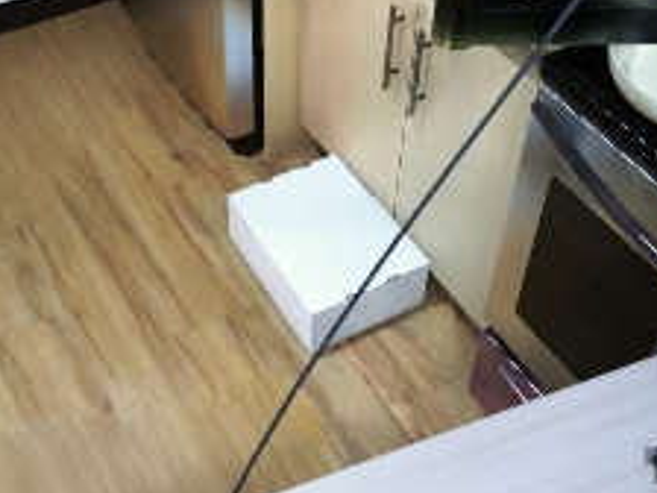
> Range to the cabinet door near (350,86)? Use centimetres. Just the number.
222
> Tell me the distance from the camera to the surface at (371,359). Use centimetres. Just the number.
220
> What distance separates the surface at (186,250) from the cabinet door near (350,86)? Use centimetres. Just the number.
55
